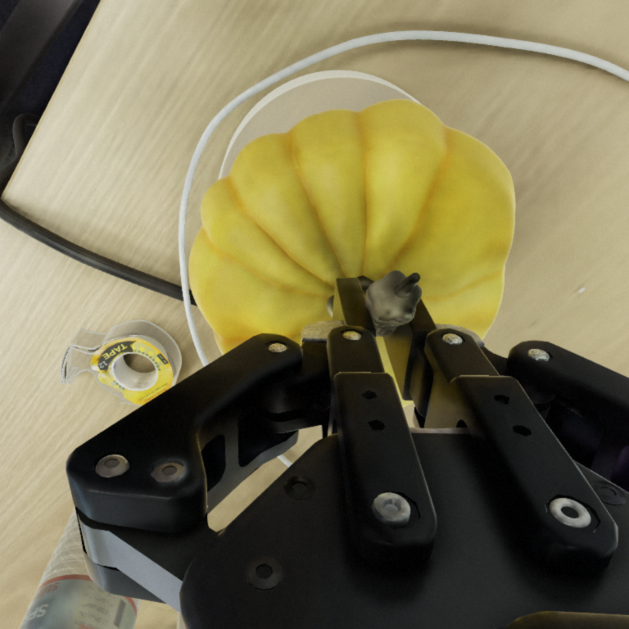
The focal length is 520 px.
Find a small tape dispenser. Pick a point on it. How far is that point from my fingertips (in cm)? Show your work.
Where the fingertips would meet: pixel (371, 305), depth ≈ 17.1 cm
Small tape dispenser: pixel (133, 336), depth ≈ 32.4 cm
Ahead = object depth - fingertip depth = 32.4 - 17.1 = 15.3 cm
Right of the fingertips ≈ -11.9 cm
Down from the fingertips ≈ 1.6 cm
Straight-line distance = √(ahead² + right² + down²) = √(15.3² + (-11.9)² + 1.6²) = 19.4 cm
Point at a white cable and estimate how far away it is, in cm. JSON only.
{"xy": [184, 201], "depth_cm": 27.4}
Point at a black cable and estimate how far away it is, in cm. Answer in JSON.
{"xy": [162, 287], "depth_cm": 30.7}
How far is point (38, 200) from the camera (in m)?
0.307
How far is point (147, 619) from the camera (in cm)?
48.4
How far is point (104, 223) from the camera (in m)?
0.312
